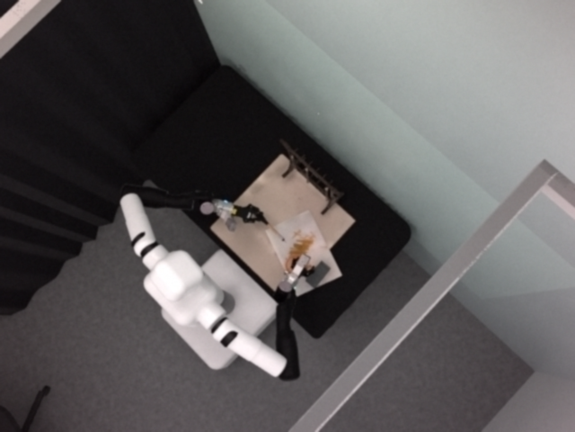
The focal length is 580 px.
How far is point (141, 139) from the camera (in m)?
3.16
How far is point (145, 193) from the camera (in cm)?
247.0
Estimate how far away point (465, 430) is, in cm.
324.6
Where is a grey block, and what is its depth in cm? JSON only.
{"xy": [319, 270], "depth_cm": 267.6}
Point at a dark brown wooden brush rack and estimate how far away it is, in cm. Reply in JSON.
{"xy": [332, 190], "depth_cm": 240.9}
